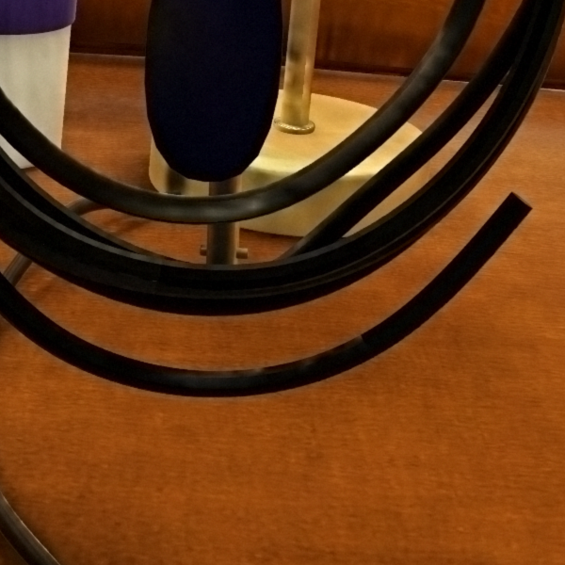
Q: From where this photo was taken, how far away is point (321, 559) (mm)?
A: 455 mm.
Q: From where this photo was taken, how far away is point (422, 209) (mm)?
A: 318 mm.
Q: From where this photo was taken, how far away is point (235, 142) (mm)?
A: 290 mm.
